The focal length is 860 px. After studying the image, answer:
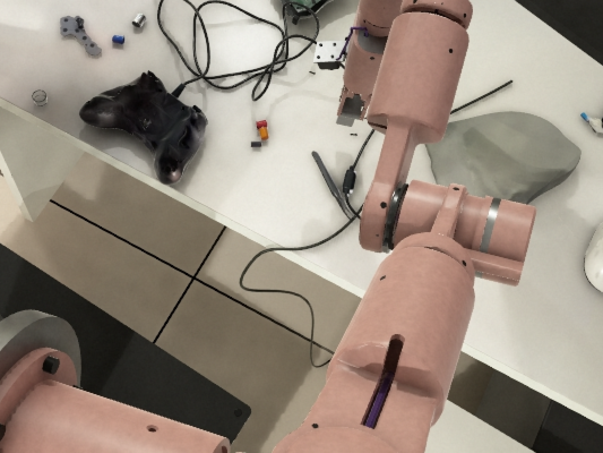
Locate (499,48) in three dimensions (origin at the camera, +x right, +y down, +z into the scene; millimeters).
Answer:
(273, -246, 1191)

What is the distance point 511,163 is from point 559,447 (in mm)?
439

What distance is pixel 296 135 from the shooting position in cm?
110.4

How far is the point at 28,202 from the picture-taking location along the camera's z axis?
1758 millimetres

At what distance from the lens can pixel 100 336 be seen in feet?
4.675

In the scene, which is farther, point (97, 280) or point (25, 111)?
point (97, 280)

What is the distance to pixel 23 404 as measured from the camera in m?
0.484

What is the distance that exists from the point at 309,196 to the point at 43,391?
24.09 inches

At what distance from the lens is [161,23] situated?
1150 mm

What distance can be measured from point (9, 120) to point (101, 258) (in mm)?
412

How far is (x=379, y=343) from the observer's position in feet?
1.657

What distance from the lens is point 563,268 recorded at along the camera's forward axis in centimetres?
107.0

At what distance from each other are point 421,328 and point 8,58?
79.0 centimetres

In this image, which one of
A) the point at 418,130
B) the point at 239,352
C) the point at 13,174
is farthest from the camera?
the point at 239,352

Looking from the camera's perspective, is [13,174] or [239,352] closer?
[13,174]

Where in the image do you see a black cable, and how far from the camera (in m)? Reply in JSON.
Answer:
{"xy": [318, 25], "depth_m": 1.128}

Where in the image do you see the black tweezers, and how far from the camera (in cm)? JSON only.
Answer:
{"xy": [328, 179], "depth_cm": 107.7}

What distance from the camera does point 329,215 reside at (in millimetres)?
1065

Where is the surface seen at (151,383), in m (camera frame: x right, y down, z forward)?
(-0.248, 0.258, 1.404)

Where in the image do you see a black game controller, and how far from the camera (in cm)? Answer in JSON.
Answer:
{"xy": [168, 144], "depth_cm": 103.0}
